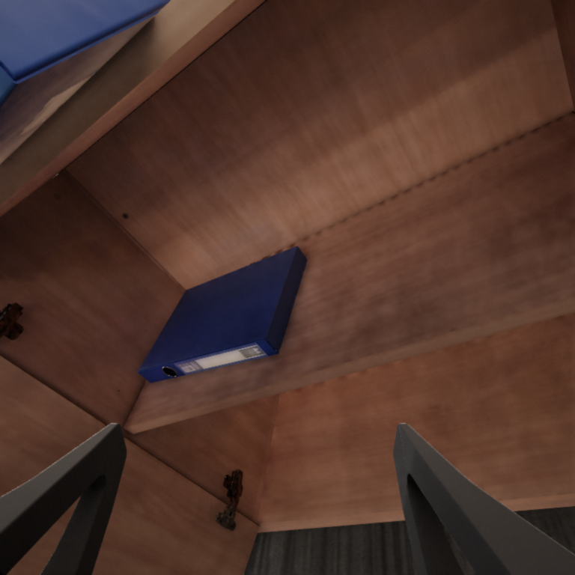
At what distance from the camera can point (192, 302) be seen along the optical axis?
2.842ft

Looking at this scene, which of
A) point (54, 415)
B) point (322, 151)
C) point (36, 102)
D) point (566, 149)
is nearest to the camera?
point (36, 102)

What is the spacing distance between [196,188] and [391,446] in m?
0.701

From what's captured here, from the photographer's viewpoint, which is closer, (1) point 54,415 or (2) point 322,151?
(1) point 54,415

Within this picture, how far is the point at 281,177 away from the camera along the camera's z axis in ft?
2.559

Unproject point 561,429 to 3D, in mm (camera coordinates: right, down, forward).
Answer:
(497, 257, 719)

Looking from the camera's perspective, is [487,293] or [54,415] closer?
[487,293]

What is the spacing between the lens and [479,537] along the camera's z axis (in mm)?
77

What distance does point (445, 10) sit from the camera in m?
0.575

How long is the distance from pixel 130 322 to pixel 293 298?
0.370 metres

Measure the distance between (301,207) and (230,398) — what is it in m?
0.407

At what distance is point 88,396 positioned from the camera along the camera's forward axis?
0.704 m

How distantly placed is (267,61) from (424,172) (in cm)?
33.8

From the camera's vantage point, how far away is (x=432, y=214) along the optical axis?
65.5 cm

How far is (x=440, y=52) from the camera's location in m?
0.609

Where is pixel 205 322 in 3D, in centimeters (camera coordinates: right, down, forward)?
(-15.7, 6.7, 76.0)

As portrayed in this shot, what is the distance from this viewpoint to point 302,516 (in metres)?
0.887
